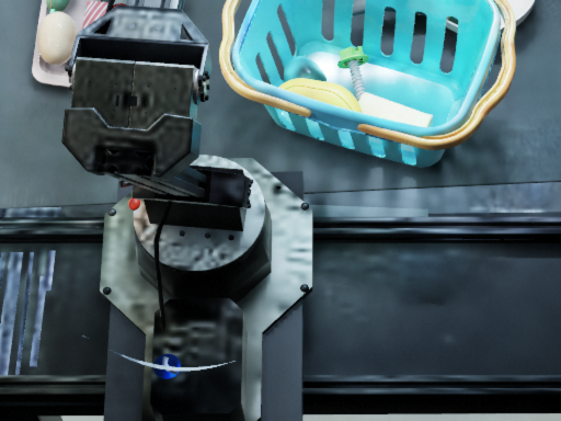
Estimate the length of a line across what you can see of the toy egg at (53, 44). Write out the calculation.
Real size ≈ 5.6 cm
Edge pixels: (48, 63), (63, 13)
Size in pixels = √((63 - 48)² + (63 - 13)²) = 52 px
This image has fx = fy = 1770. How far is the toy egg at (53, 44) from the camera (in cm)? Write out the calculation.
Depth = focal length · real size / size in pixels = 1770 · 5.6 / 52 = 190.6 cm
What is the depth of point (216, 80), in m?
1.849
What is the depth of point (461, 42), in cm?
178.3
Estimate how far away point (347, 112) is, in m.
1.668
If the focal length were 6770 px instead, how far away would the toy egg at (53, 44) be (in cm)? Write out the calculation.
Depth = focal length · real size / size in pixels = 6770 · 5.6 / 52 = 729.1 cm
